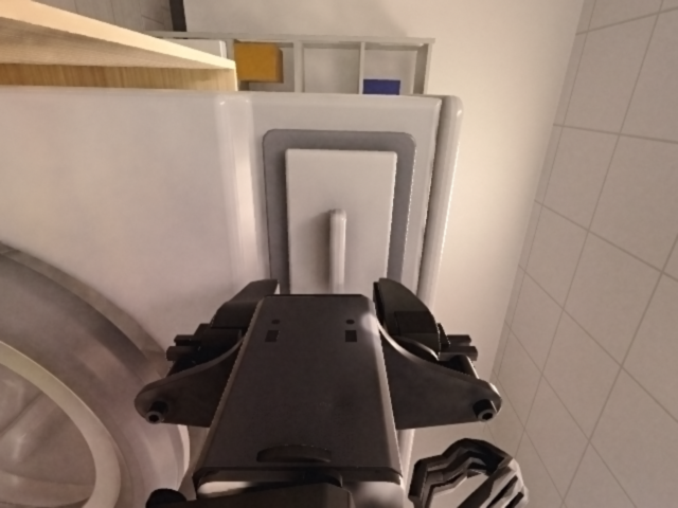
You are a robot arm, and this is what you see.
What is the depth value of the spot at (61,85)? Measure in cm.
46.9
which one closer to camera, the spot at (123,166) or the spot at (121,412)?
spot at (123,166)
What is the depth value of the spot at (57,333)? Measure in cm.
15.8
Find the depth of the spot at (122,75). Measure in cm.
46.4
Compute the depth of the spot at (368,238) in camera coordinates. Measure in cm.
16.9
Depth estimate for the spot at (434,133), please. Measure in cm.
15.6
